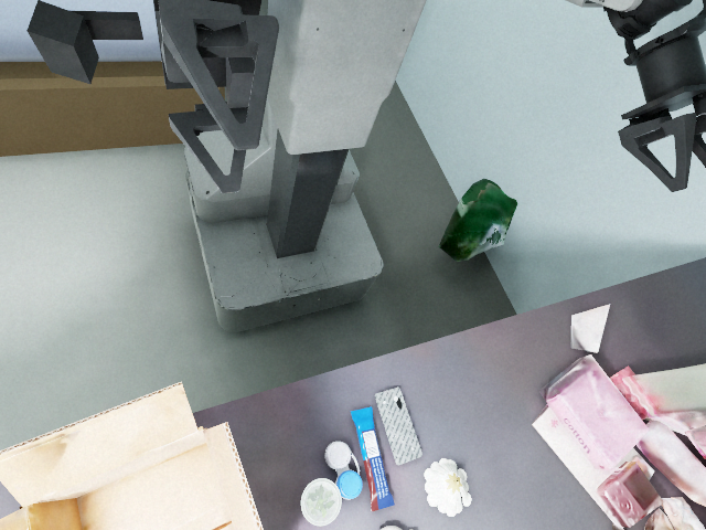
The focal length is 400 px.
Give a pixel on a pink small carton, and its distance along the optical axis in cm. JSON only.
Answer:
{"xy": [610, 430], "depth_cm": 55.6}

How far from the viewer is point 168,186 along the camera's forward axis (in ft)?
4.73

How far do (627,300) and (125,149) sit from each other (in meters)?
1.60

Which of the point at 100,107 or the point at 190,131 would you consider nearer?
the point at 190,131

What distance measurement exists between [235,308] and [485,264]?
1.04m

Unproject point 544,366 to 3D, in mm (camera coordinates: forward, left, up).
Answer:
(616, -294, -155)

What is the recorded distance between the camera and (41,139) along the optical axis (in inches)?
51.54

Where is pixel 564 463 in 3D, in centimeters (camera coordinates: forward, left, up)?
(55.1, -29.0, -27.2)

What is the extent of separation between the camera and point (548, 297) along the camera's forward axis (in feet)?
4.59

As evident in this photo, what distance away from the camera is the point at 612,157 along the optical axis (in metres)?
1.10

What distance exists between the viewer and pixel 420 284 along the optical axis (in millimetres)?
1513

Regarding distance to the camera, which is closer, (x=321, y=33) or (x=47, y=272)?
(x=321, y=33)

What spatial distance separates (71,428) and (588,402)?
0.61 m

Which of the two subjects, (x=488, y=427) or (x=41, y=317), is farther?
(x=41, y=317)

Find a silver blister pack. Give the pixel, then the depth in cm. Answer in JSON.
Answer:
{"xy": [400, 424], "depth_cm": 51.6}

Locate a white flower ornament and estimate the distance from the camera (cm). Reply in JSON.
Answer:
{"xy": [442, 491], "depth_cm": 48.1}

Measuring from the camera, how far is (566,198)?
4.140 feet

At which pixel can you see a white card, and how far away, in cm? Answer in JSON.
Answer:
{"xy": [590, 329], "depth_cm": 66.5}

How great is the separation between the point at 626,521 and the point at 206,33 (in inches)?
27.57

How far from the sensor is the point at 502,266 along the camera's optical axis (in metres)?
1.58

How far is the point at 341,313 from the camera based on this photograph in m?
1.38
